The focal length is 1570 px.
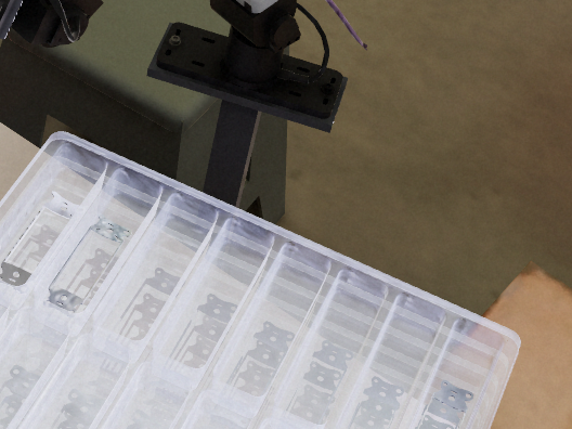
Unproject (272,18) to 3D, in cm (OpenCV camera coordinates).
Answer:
(-1.4, -20.1, 160.8)

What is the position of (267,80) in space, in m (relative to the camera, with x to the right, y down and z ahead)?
(-0.021, -0.145, 1.704)

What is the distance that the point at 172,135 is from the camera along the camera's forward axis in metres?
2.080

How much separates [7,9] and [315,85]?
1.717 ft

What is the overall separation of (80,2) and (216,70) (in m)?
0.389

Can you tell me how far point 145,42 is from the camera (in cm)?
212.7

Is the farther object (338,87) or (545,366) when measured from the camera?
(545,366)

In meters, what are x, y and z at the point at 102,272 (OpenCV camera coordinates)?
(-0.148, 0.046, 1.286)

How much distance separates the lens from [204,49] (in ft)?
5.677

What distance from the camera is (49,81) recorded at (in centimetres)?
213.9

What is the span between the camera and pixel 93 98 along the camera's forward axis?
2114 mm

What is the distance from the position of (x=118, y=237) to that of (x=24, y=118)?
93.1 cm

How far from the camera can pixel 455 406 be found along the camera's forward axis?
1270 mm

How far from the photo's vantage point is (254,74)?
169.1 cm

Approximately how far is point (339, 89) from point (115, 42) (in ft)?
1.587

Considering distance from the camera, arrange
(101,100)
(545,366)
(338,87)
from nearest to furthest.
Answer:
(338,87) → (545,366) → (101,100)

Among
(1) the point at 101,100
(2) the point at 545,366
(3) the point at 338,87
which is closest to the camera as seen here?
(3) the point at 338,87

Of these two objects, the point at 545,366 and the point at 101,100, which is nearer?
the point at 545,366

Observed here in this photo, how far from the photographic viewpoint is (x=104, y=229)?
131.5cm

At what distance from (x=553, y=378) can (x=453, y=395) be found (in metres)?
0.634

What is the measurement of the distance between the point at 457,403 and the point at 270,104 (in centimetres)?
53.6

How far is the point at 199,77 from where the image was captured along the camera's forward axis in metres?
1.708
